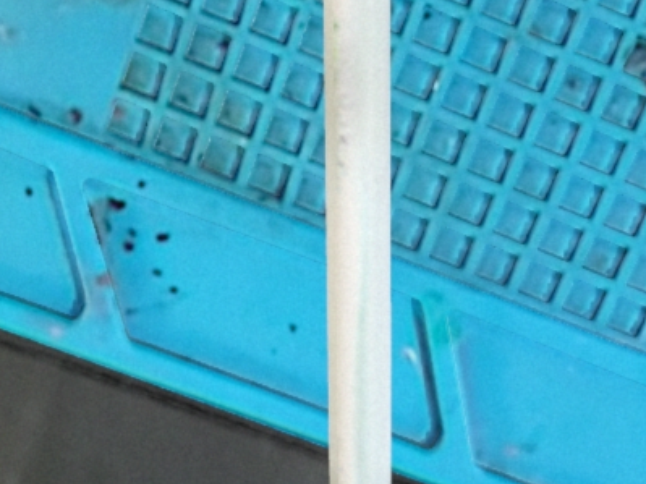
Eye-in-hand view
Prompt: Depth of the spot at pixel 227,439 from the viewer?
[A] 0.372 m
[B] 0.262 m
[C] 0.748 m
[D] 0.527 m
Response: [B]

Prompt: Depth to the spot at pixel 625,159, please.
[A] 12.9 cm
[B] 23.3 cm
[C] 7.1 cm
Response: [B]

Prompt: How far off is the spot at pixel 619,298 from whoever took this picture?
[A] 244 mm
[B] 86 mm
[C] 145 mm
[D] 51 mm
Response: [A]

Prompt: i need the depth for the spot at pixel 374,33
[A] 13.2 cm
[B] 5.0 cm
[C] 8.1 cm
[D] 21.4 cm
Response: [A]

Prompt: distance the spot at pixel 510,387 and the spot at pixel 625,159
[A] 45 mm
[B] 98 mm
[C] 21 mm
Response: [A]

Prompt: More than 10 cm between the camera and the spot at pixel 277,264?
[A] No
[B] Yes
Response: [B]

